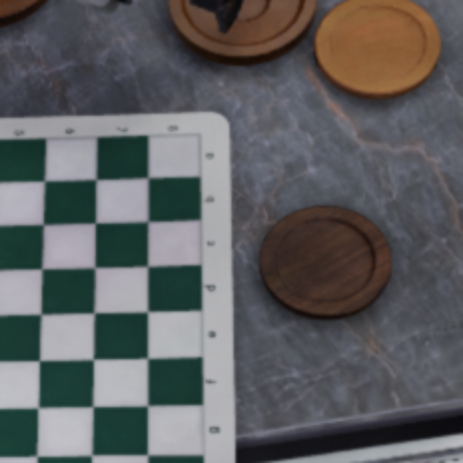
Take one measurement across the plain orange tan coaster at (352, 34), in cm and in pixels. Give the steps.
Physical size ≈ 9.1 cm
Opposite edges: (313, 46), (441, 46)
Size in pixels = 441 - 313 = 128 px
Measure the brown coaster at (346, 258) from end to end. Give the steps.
Physical size ≈ 9.0 cm
Opposite edges: (259, 263), (390, 263)
Size in pixels = 390 - 259 = 131 px
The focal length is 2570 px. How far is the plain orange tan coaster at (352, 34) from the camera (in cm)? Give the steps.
Depth = focal length * physical size / size in pixels = 2570 * 9.1 / 128 = 182.7 cm
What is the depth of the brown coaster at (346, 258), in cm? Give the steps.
Depth = focal length * physical size / size in pixels = 2570 * 9.0 / 131 = 176.6 cm
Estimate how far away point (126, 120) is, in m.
1.862
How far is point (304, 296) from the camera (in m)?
1.760
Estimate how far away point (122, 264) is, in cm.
179.7
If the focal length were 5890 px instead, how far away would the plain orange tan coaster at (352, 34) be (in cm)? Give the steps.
Depth = focal length * physical size / size in pixels = 5890 * 9.1 / 128 = 418.7 cm
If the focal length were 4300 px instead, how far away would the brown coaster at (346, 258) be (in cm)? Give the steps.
Depth = focal length * physical size / size in pixels = 4300 * 9.0 / 131 = 295.4 cm
